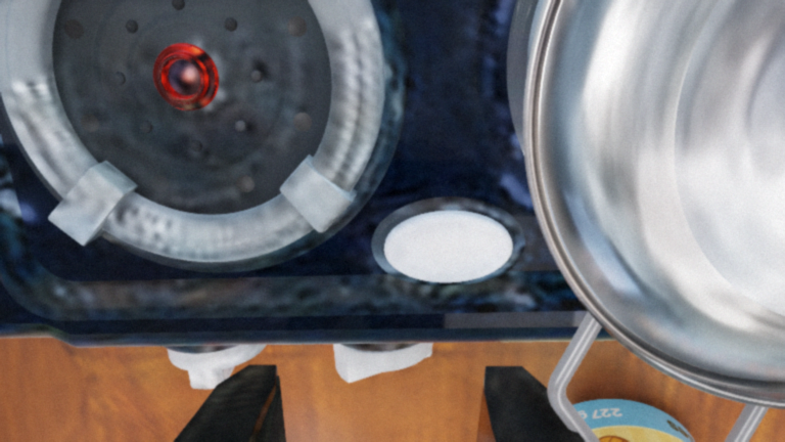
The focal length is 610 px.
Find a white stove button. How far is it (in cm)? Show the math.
Location: (425, 252)
Edges: (384, 246), (512, 246)
Size in the image = 512 − 384 = 128 px
Physical size ≈ 2.9 cm
Distance = focal length × physical size ÷ size in the image = 610 × 2.9 ÷ 128 = 13.8 cm
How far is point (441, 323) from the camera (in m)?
0.15
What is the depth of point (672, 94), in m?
0.08
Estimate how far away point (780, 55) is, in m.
0.07
